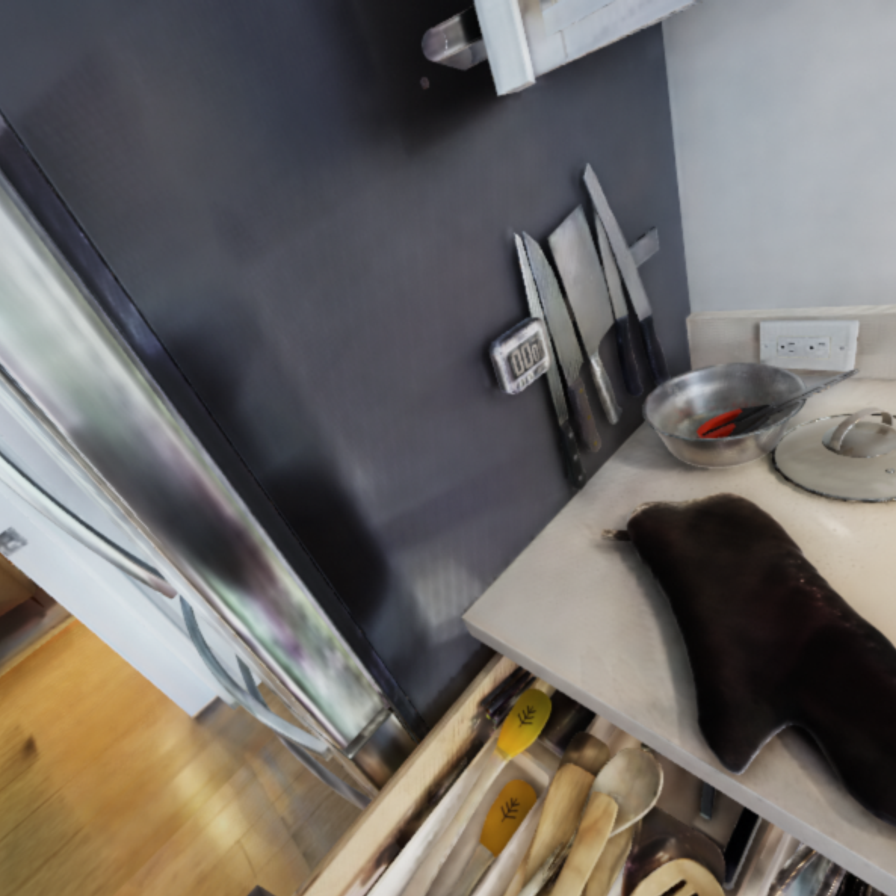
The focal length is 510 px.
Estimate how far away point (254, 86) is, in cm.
38.8
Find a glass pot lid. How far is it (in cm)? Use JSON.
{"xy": [854, 464], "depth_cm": 59.4}
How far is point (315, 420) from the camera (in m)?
0.480
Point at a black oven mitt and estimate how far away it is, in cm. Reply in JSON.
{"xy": [768, 597], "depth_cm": 48.8}
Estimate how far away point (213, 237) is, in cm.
39.3
